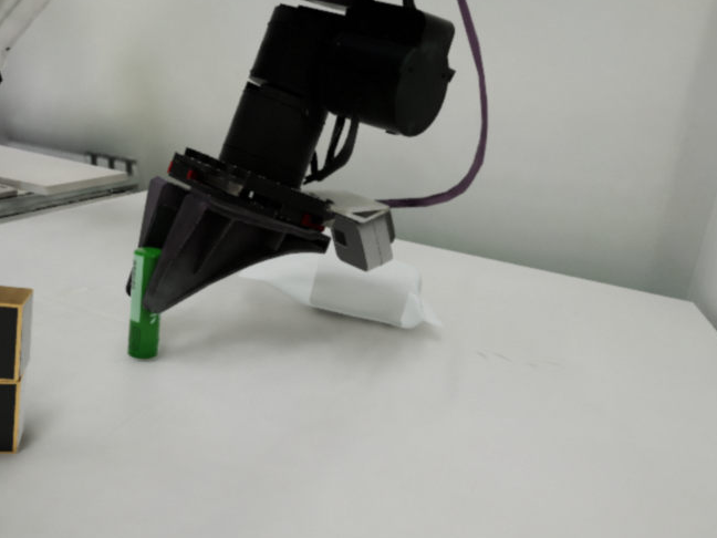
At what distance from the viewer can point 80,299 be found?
0.539m

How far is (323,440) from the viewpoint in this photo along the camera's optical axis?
1.307ft

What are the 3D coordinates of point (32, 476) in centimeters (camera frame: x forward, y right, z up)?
(32.2, -14.5, -9.2)

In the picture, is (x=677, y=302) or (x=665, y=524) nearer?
(x=665, y=524)

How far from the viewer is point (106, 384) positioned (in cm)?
41.7

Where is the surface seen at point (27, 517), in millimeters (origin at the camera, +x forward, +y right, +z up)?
(295, -135, -101)

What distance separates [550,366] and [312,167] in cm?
24.6

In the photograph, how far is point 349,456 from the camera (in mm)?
386

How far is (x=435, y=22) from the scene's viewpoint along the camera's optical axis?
0.406m

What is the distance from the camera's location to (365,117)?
0.427 m

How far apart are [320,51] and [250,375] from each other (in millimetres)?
208

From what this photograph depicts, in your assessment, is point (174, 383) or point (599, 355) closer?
point (174, 383)

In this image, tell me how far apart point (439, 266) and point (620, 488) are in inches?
17.78

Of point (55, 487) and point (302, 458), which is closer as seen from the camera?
point (55, 487)

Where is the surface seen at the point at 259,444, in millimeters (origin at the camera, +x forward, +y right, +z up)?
(382, -52, -92)

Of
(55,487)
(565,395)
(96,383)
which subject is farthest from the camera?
(565,395)

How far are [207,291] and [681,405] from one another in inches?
15.00

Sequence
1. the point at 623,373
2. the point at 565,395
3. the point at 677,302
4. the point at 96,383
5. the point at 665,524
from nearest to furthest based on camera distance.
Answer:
the point at 665,524, the point at 96,383, the point at 565,395, the point at 623,373, the point at 677,302

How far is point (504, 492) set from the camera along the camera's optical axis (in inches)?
14.91

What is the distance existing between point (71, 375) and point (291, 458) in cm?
14.4

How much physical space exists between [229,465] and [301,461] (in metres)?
0.038

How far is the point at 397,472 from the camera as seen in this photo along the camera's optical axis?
379 millimetres

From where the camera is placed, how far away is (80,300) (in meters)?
0.537
